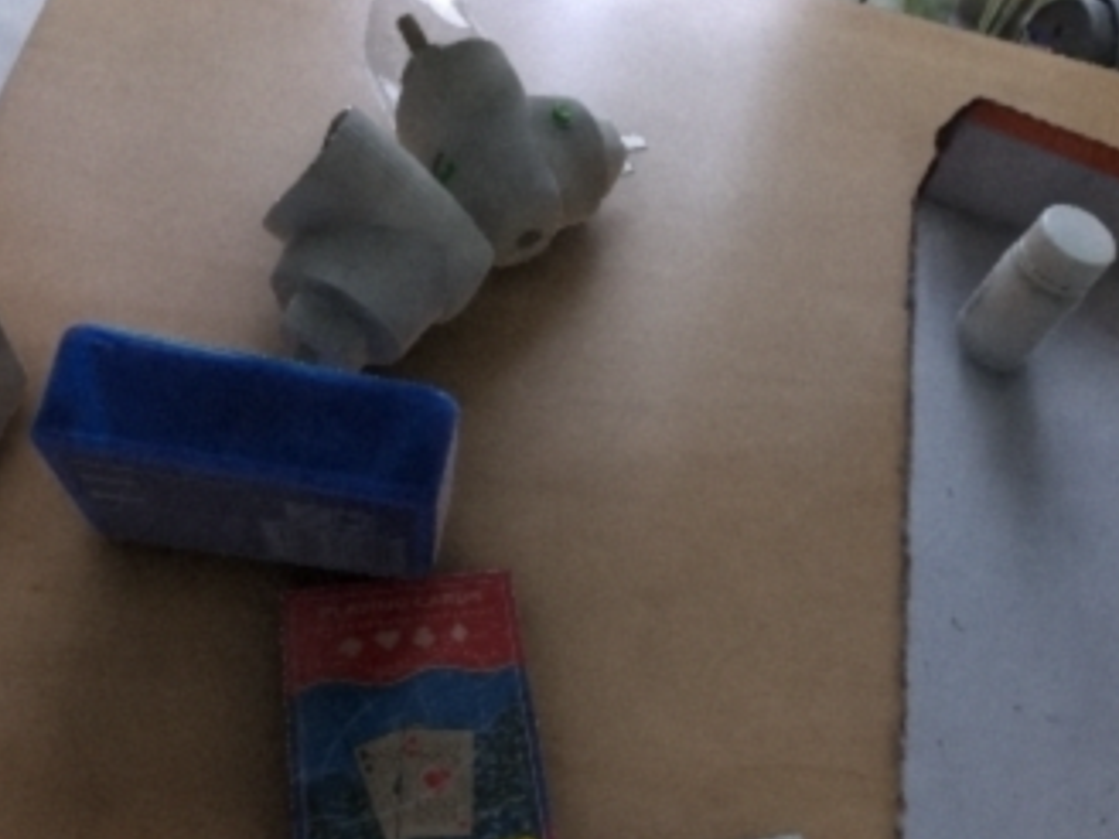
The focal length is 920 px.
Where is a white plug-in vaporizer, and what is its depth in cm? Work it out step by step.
Location: (376, 250)
Opposite edges: (279, 332), (433, 179)
Size in pixels = sqrt((433 - 279)^2 + (332 - 179)^2) = 217 px
True size ≈ 6.3 cm
Distance from the camera = focal length * true size / size in pixels = 920 * 6.3 / 217 = 26.7 cm
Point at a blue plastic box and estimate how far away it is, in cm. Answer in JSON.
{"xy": [325, 458], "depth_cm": 21.1}
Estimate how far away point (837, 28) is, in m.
0.452
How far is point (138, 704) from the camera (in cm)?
23.1
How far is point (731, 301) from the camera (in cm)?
34.8
